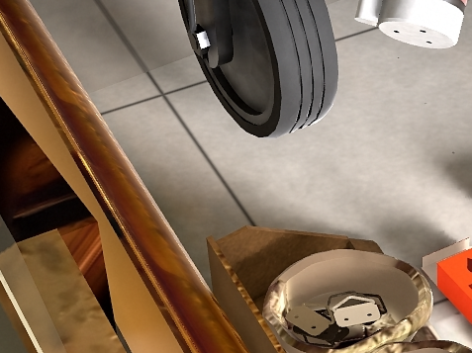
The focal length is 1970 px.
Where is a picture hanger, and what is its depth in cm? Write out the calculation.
Pixel: (355, 316)
Endpoints: (333, 314), (376, 305)
Size in the image = √((376 - 333)² + (314 - 305)²) = 44 px
True size ≈ 2.8 cm
Distance from the camera = focal length × true size / size in the image = 1970 × 2.8 / 44 = 125.4 cm
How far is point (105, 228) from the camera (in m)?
1.277
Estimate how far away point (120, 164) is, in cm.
135.4
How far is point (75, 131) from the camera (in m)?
1.369
